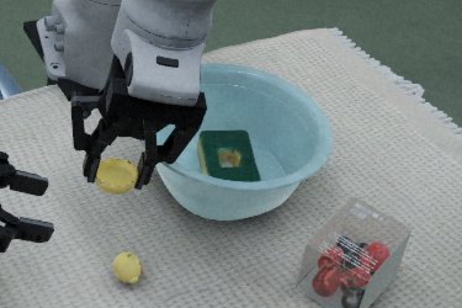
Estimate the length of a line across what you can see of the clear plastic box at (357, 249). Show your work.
Real size ~ 13.1 cm
Edges: (321, 304), (382, 211)
Size in the image = sqrt((382 - 321)**2 + (304 - 211)**2) = 111 px
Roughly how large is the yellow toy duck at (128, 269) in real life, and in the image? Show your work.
Real size ~ 3.4 cm
Edges: (115, 258), (138, 277)
Size in the image = sqrt((138 - 115)**2 + (277 - 258)**2) = 30 px
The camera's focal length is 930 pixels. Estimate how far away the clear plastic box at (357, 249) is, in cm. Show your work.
Distance from the camera = focal length * real size / size in the image = 930 * 13.1 / 111 = 109.8 cm
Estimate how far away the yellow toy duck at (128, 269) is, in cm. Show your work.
Distance from the camera = focal length * real size / size in the image = 930 * 3.4 / 30 = 105.4 cm
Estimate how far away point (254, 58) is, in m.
1.487
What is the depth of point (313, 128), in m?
1.228
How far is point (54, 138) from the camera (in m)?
1.274
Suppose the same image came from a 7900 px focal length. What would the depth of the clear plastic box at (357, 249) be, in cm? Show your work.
Distance from the camera = focal length * real size / size in the image = 7900 * 13.1 / 111 = 932.3 cm
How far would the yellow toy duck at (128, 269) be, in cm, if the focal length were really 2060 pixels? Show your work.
Distance from the camera = focal length * real size / size in the image = 2060 * 3.4 / 30 = 233.5 cm
